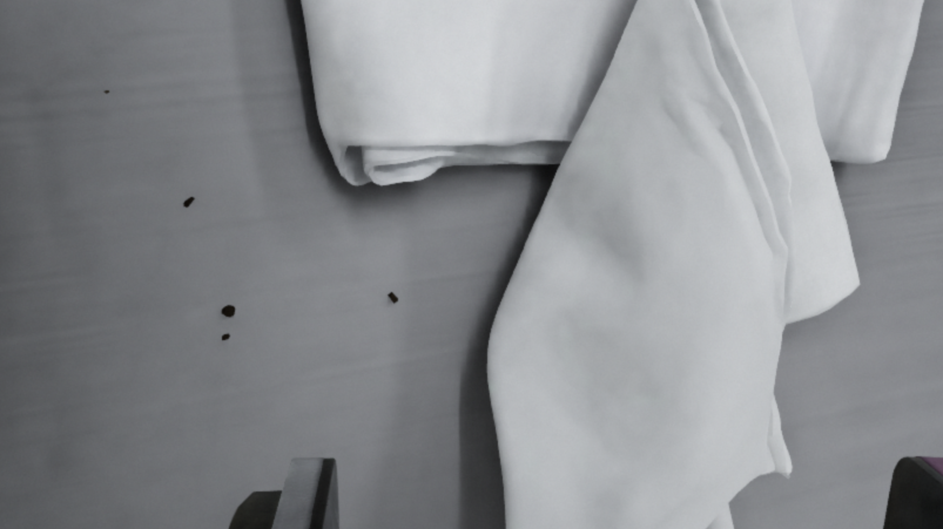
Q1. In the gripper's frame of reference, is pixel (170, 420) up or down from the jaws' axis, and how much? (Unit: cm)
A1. 3 down

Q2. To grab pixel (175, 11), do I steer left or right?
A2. left

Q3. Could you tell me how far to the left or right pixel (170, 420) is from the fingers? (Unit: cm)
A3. 10 left

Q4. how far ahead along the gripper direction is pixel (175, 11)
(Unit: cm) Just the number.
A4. 10

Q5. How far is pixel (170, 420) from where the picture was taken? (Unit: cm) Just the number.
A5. 27

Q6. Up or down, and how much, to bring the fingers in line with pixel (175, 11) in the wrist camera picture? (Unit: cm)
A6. 7 up

